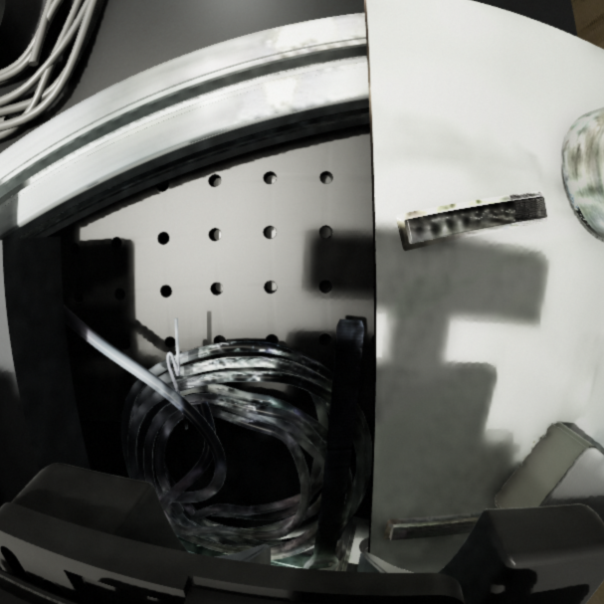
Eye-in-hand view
Question: Let me know the depth of the black strap at (347, 365). Use a full sentence.
Answer: The range from the camera to the black strap at (347, 365) is 16.5 centimetres.

Question: Estimate the distance between the camera and the cable coil at (185, 386). Use a full sentence.
Answer: The camera's distance to the cable coil at (185, 386) comes out to 16.1 centimetres.

Question: How much is the distance from the black strap at (347, 365) to the cable coil at (185, 386)? Use a full sentence.
Answer: The real-world distance between the black strap at (347, 365) and the cable coil at (185, 386) is approximately 7.2 centimetres.

